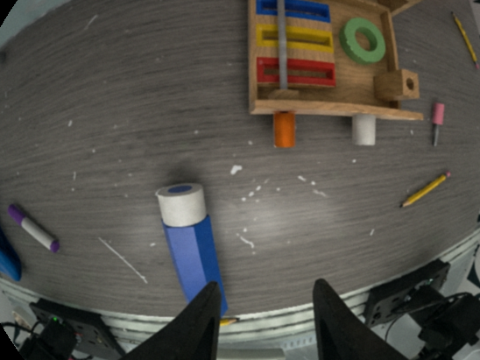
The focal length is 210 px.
The pin near (437,106) is located 0.291 m from the end effector's fingertips.
The blue white cylinder lies ahead of the gripper tips, along the gripper axis, by 0.069 m.
For the fingertips to be even with the spot at (462,88), the arm must advance 0.197 m.
